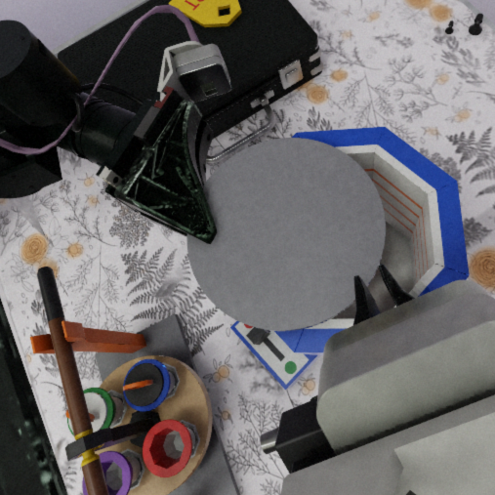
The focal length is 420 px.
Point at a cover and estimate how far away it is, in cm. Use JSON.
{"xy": [298, 240], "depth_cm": 32.6}
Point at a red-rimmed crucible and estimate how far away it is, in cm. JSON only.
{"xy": [167, 449], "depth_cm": 38.4}
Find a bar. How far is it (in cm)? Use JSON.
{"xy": [45, 280], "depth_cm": 36.1}
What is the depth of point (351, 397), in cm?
7.7
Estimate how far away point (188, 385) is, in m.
0.411
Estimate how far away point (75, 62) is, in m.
0.543
